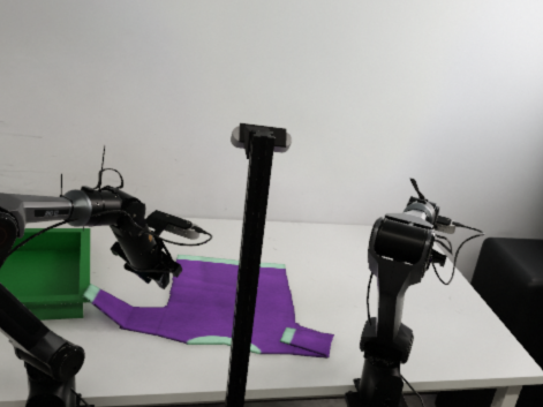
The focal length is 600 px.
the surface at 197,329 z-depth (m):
1.34
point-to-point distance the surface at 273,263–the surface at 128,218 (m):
0.70
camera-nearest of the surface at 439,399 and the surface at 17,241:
surface at 17,241
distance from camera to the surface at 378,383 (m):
1.10
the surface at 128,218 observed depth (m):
1.02
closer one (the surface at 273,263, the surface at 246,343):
surface at 246,343
